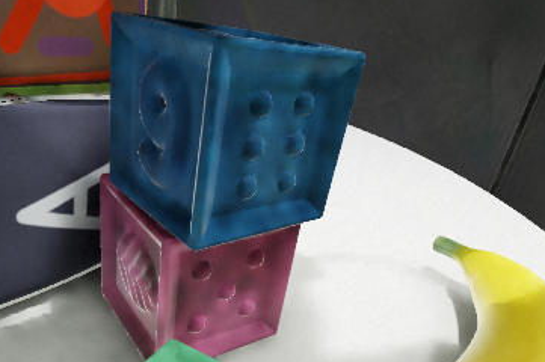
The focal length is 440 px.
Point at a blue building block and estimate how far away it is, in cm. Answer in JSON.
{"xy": [258, 104], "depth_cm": 10.9}
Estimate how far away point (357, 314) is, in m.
0.197
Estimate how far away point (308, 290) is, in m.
0.209
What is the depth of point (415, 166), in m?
0.446
